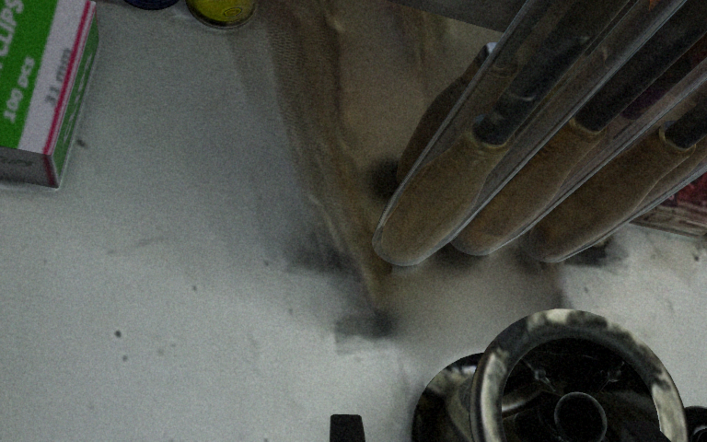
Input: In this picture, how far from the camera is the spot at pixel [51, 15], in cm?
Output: About 31.4 centimeters
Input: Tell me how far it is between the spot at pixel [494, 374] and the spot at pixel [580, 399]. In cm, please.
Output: About 3.2 centimeters
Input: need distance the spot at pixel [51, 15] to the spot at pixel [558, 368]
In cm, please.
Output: About 23.6 centimeters
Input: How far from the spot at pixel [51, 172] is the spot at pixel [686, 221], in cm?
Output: About 27.2 centimeters
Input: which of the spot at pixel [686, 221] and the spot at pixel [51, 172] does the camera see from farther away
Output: The spot at pixel [686, 221]
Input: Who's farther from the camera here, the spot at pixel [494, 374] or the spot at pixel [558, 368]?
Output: The spot at pixel [558, 368]
